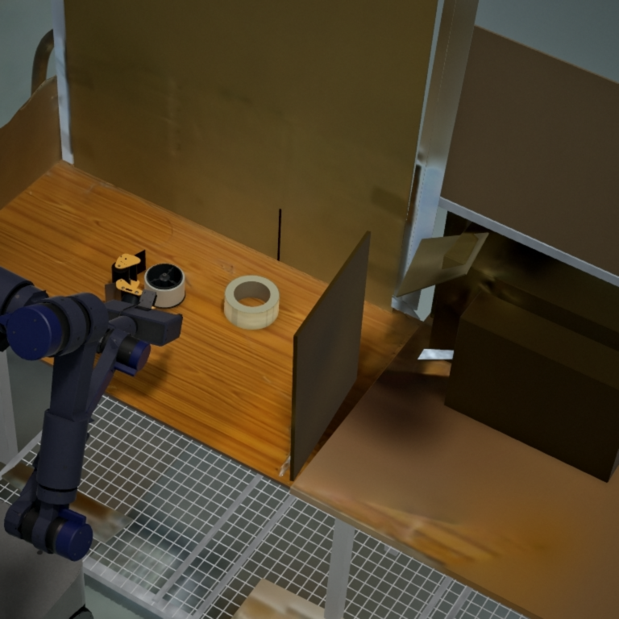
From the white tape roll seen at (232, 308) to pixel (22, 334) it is 2.7 ft.
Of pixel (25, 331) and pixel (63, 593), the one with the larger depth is pixel (63, 593).
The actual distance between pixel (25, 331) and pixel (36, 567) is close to 3.4 ft.
